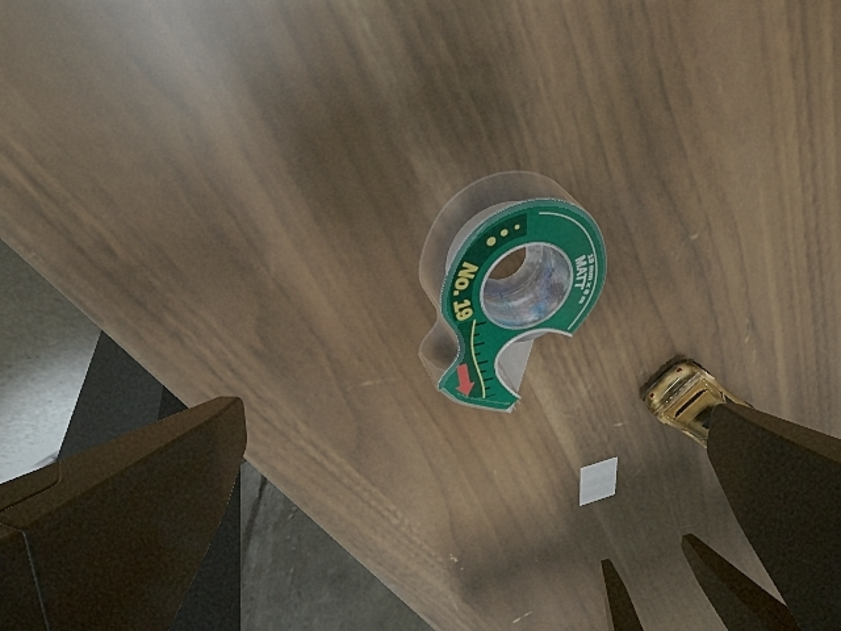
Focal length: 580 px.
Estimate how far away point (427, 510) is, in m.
0.26
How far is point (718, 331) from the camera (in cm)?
24.8
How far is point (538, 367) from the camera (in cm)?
23.2
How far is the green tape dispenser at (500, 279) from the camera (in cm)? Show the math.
True span ≈ 7.5 cm
Edges: (428, 373), (568, 193)
Apparent span = √((568 − 428)² + (373 − 193)²) = 228 px
Distance = focal length × true span / apparent span = 580 × 7.5 / 228 = 19.1 cm
